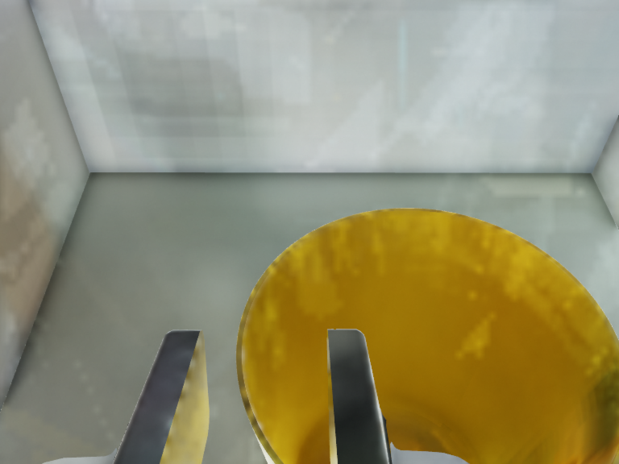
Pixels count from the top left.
What depth does the camera see pixel (429, 394) at?
Approximately 19.0 cm.
Is pixel (202, 10) less than 35 cm from the camera?
Yes.
What depth would a depth sensor at the camera report for pixel (582, 13)?
Approximately 22.5 cm.
Depth to pixel (93, 380), please.
Approximately 20.9 cm.
What distance separates pixel (322, 349) from the camera?
Approximately 17.1 cm.
